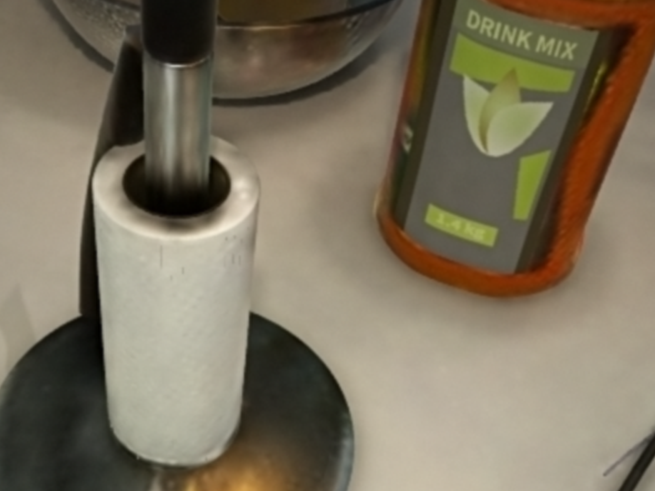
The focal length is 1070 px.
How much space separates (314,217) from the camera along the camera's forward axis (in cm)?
67.8

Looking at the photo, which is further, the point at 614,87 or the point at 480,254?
the point at 480,254

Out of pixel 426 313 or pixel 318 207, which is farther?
pixel 318 207

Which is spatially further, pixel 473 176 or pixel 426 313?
pixel 426 313

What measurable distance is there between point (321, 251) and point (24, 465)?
0.750ft

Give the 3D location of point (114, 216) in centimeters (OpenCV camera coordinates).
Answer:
(-8.0, -1.1, 40.2)

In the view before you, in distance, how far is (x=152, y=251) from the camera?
40.2 cm

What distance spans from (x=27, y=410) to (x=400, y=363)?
204 millimetres

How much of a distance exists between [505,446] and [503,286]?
0.109 metres

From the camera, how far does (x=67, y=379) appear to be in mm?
547

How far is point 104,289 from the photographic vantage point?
1.444ft

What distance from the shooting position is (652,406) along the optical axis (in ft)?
1.967

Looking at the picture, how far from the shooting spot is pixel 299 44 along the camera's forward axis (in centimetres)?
67.3

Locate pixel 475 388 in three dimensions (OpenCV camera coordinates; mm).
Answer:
(82, 80, 594)

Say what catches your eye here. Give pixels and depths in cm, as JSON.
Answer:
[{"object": "orange canister", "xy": [498, 49], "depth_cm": 53.6}]

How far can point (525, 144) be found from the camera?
56.7cm

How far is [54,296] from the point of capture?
1.986 ft

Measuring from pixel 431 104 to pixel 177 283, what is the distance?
224 mm
